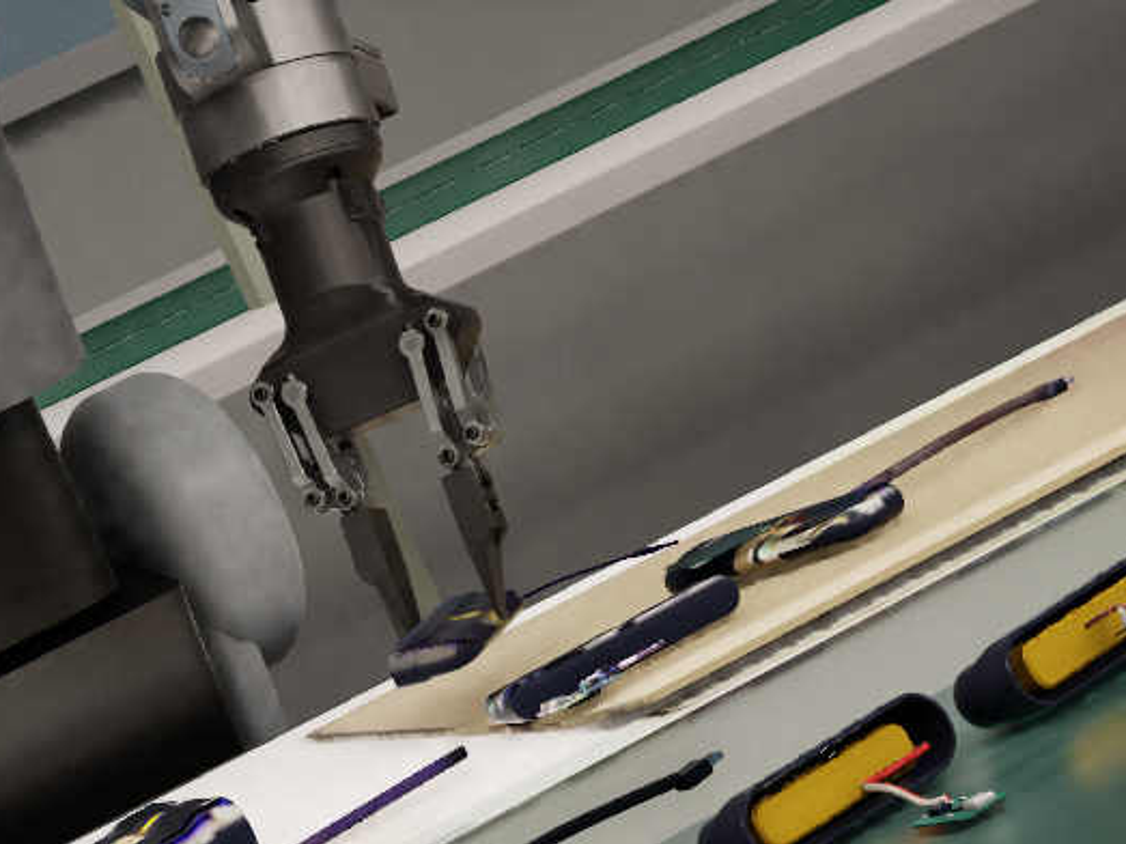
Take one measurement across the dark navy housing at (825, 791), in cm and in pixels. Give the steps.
Physical size ≈ 2.8 cm
Edges: (802, 753), (849, 828)
Size in pixels = √((849 − 802)² + (828 − 753)²) = 89 px
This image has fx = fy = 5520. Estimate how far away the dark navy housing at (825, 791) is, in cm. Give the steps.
Depth = focal length × physical size / size in pixels = 5520 × 2.8 / 89 = 173.7 cm
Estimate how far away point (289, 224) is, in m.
2.14
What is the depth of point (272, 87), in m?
2.13
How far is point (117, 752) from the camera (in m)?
2.36
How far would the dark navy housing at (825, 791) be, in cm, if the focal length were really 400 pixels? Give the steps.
Depth = focal length × physical size / size in pixels = 400 × 2.8 / 89 = 12.6 cm
